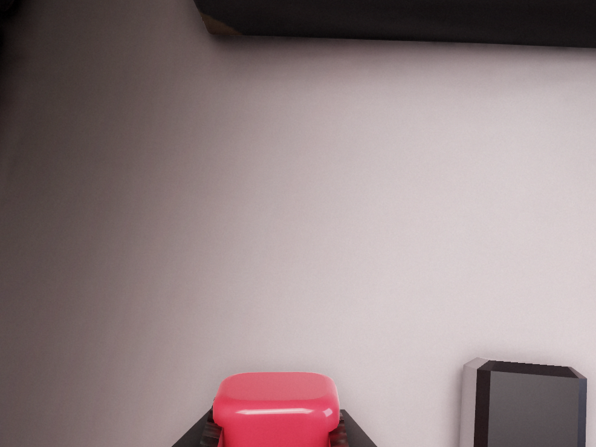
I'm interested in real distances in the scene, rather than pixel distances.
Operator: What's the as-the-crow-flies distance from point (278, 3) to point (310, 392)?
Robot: Around 8.2cm, point to point.
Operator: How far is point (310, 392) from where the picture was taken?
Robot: Its depth is about 11.7cm.
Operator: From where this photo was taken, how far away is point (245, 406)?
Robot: Maybe 11.2cm.
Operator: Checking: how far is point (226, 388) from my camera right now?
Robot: Around 11.9cm.
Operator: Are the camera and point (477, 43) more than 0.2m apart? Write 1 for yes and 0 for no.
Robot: 0
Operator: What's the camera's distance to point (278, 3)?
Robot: Somewhere near 15.2cm.
